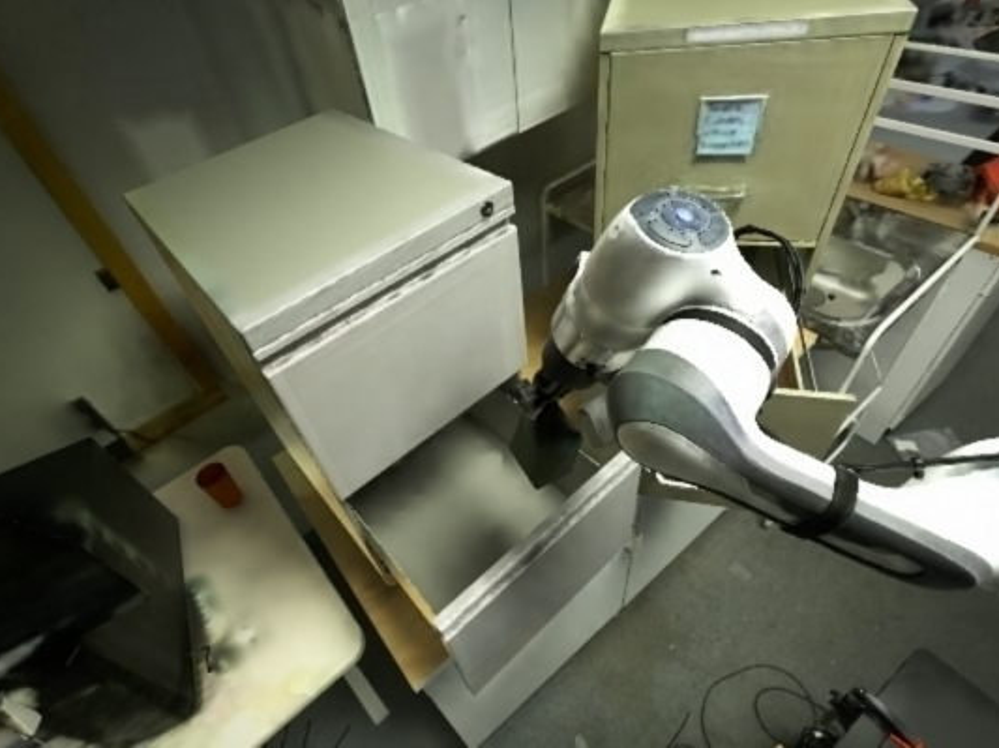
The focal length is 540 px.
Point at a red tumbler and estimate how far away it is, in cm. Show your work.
Location: (222, 490)
Opposite edges: (205, 467), (233, 507)
Size in pixels = √((233 - 205)² + (507 - 467)²) = 49 px
Actual size ≈ 13.2 cm
Depth = focal length · actual size / size in pixels = 540 · 13.2 / 49 = 145.5 cm
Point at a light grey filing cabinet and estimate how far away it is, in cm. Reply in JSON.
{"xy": [328, 317], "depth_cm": 60.3}
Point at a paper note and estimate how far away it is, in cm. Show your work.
Location: (716, 132)
Opposite edges: (727, 153), (729, 103)
Size in pixels = √((729 - 727)² + (153 - 103)²) = 50 px
Actual size ≈ 7.0 cm
Depth = focal length · actual size / size in pixels = 540 · 7.0 / 50 = 75.6 cm
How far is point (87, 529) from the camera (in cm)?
101.2
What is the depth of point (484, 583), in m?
0.670
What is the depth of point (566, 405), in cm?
129.3
